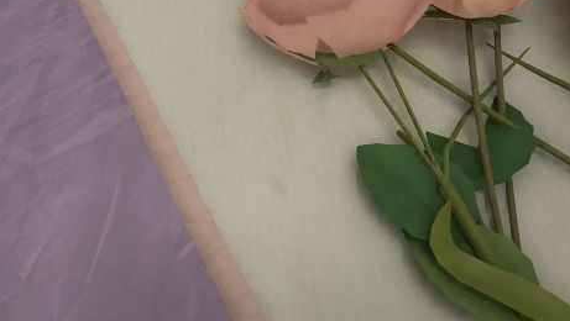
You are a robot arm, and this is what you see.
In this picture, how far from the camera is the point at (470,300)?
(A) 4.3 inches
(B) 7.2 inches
B

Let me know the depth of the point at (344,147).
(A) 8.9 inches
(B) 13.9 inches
A

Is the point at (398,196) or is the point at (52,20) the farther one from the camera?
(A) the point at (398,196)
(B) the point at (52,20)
B

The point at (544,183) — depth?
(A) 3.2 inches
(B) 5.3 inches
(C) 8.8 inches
C

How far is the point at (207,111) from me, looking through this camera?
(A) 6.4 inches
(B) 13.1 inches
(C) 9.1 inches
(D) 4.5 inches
C

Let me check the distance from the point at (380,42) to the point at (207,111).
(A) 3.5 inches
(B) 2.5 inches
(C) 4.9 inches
A

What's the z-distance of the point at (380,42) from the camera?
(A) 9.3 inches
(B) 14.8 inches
A

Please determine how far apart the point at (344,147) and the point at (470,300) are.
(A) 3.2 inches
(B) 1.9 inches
A

